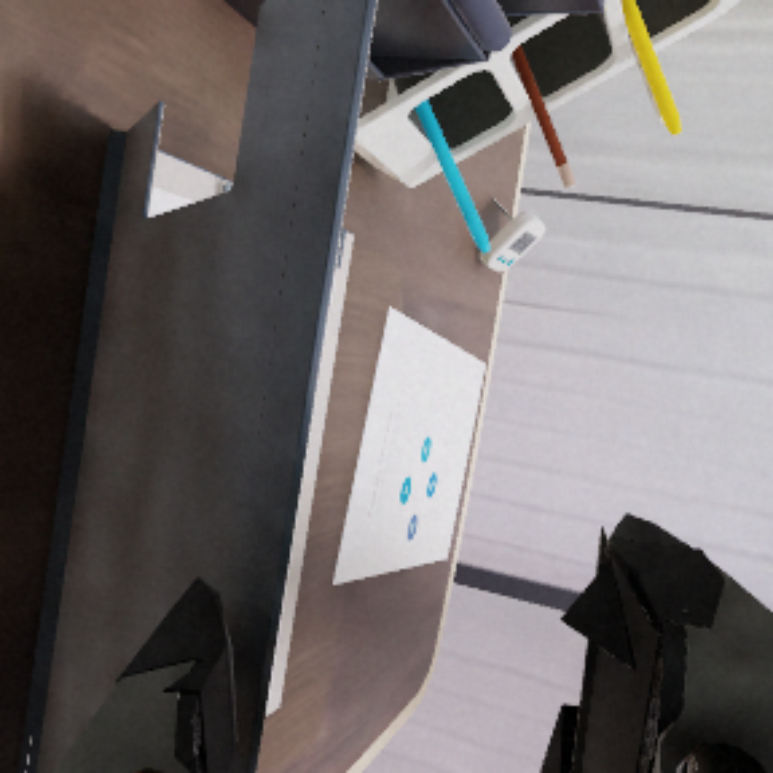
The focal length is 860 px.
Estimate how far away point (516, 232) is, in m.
0.801
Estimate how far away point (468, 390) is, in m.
0.873
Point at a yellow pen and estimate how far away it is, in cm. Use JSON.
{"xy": [656, 84], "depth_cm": 46.9}
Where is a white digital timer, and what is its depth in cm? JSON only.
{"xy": [522, 224], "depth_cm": 79.9}
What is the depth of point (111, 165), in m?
0.343
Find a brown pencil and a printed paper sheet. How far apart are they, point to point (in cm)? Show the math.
Brown pencil: pixel (538, 108), depth ≈ 51.7 cm
Printed paper sheet: pixel (403, 484), depth ≈ 73.9 cm
Difference across the image ≈ 26.2 cm
Depth difference = 73.9 − 51.7 = 22.2 cm
Total distance = √(difference across the image² + depth difference²) = √(26.2² + 22.2²) = 34.3 cm
